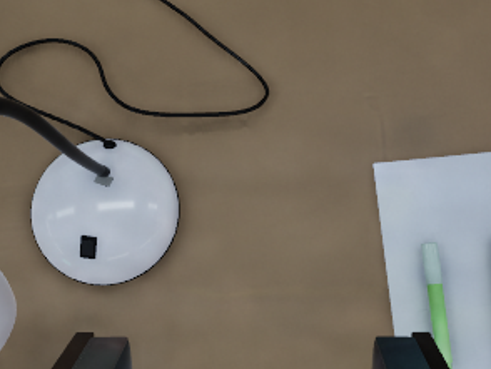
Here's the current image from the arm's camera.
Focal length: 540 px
TCP lateral offset to the spot at pixel x=132, y=154: 13 cm left
forward gap from fingertips along the gripper's pointing direction to the spot at pixel x=132, y=154: 36 cm
sideways offset of the spot at pixel x=191, y=232 from fingertips: 7 cm left
